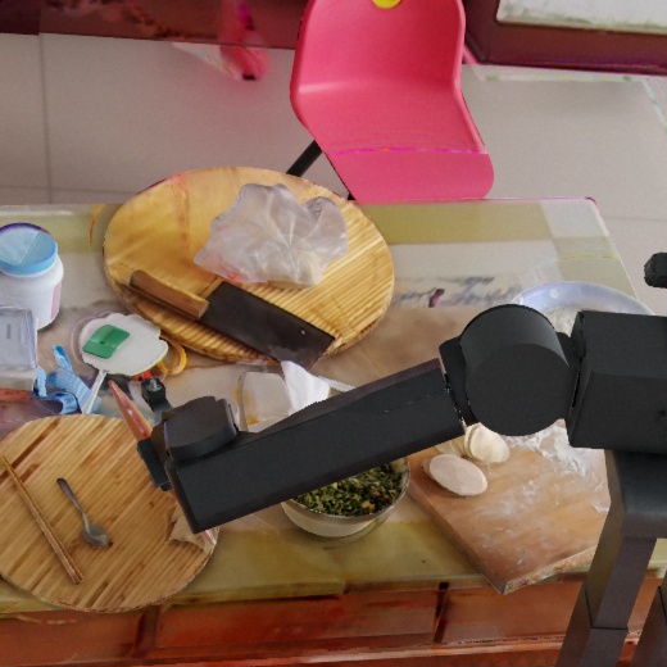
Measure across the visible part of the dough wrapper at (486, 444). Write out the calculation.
Actual span ≈ 6.0 cm
Edges: (472, 437), (507, 456)
Span in the image = √((507 − 472)² + (456 − 437)²) = 40 px
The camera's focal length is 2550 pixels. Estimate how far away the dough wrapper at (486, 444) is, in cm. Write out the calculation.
Depth = focal length × actual span / span in the image = 2550 × 6.0 / 40 = 382.5 cm
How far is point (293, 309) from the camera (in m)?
3.787
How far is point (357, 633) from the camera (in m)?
3.534
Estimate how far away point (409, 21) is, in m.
4.532
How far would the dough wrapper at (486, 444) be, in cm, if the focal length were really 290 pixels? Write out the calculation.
Depth = focal length × actual span / span in the image = 290 × 6.0 / 40 = 43.5 cm
